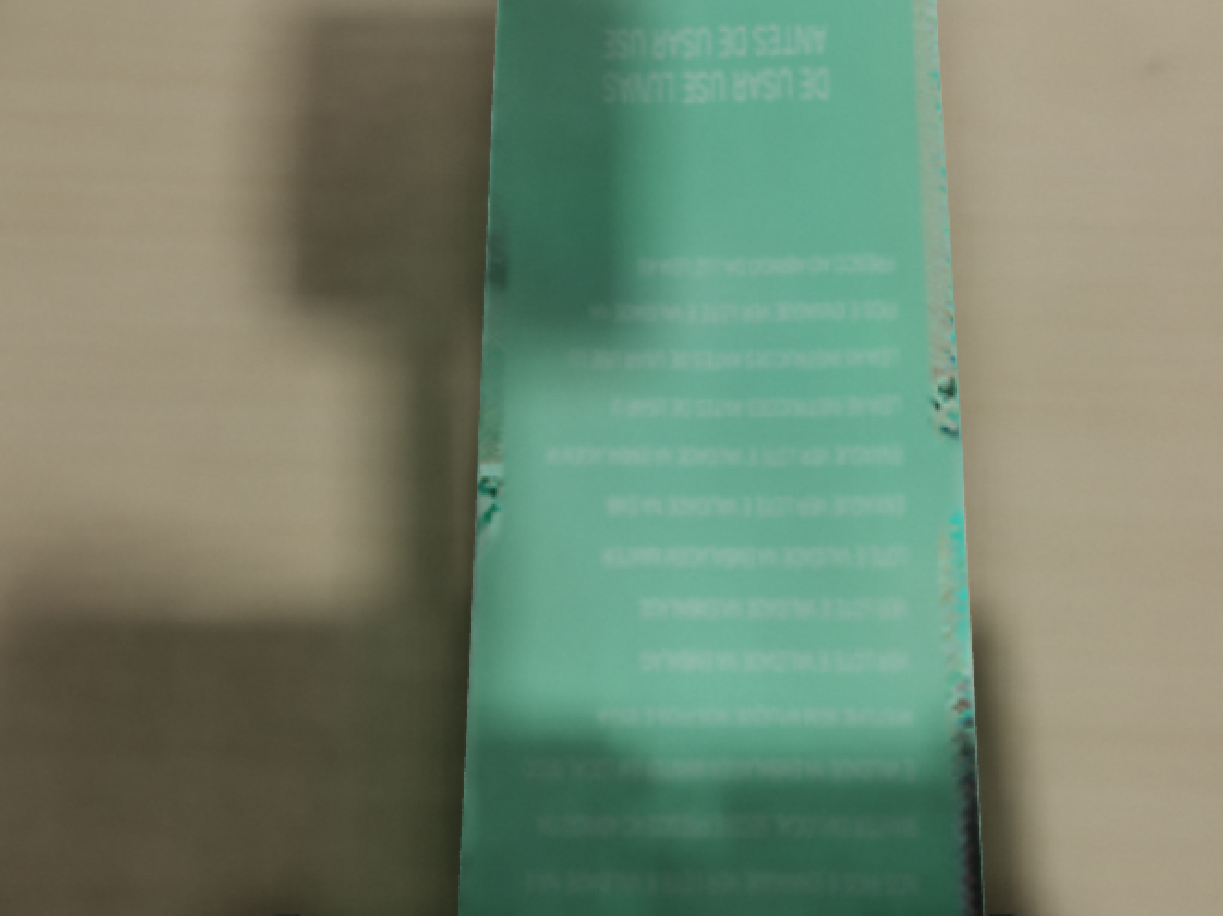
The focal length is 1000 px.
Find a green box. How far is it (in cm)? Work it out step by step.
Location: (697, 691)
Edges: (473, 584), (968, 584)
Size in the image = 968 - 473 = 495 px
Physical size ≈ 4.7 cm
Depth = focal length * physical size / size in the image = 1000 * 4.7 / 495 = 9.5 cm
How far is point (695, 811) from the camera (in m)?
0.091
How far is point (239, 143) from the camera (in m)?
0.138
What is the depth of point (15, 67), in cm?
14.1
